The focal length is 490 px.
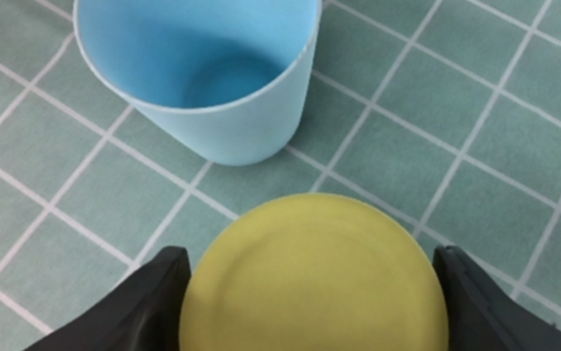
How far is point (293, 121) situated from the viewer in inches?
7.60

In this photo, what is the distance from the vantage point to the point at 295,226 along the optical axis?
4.20 inches

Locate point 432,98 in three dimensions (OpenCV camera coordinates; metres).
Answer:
(0.071, -0.036, 0.222)

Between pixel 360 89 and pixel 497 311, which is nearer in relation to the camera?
pixel 497 311

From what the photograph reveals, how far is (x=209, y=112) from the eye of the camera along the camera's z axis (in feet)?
0.46

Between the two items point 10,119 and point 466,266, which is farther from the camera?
point 10,119

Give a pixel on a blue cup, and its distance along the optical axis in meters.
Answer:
(148, 10), 0.189 meters

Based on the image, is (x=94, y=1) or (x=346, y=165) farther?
(x=346, y=165)

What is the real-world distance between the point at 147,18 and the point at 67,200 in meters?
0.09

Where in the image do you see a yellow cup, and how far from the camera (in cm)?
(300, 311), 10.2 cm

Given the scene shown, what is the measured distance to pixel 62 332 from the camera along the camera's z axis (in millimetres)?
89

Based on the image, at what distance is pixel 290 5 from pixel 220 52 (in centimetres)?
5.4

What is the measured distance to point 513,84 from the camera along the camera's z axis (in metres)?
0.22

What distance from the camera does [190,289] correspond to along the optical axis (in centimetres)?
10.6

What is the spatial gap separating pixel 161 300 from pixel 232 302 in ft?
0.05

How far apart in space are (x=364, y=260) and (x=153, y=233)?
0.13m

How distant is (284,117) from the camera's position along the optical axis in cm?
17.6

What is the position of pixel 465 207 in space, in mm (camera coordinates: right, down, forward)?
(81, 14, 207)

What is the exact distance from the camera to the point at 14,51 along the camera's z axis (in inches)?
9.83
